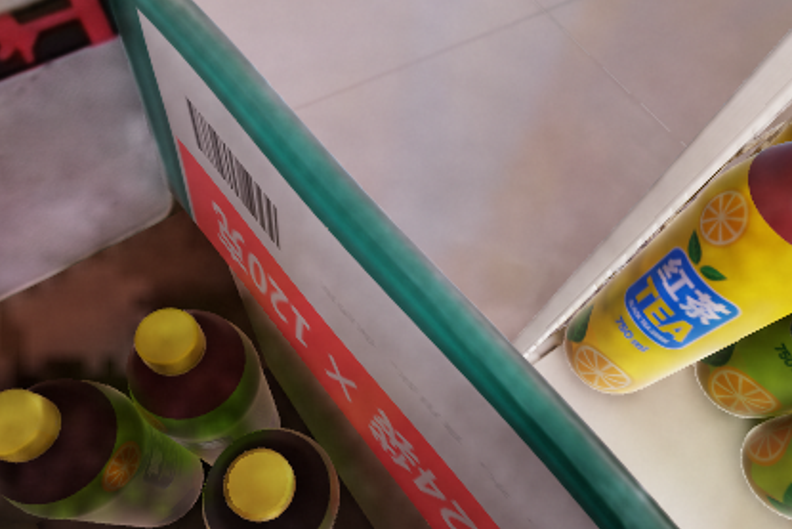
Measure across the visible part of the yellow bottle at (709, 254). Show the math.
Physical span ≈ 7.4 cm
Edge pixels: (685, 210), (752, 332)
Span in the image = √((752 − 685)² + (332 − 210)²) = 139 px
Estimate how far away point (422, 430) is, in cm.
14.8
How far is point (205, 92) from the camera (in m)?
0.14
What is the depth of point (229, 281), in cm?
34.2
